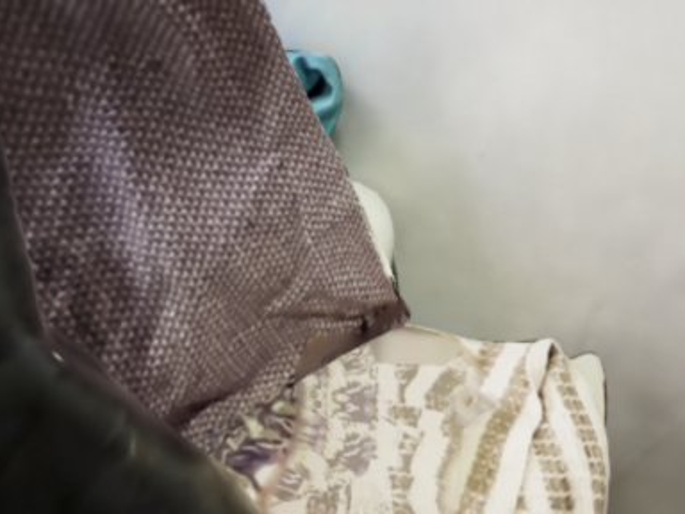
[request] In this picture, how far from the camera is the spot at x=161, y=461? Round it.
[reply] 21 cm.
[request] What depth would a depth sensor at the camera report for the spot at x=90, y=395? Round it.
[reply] 19 cm.
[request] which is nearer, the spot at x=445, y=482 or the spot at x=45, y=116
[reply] The spot at x=45, y=116.
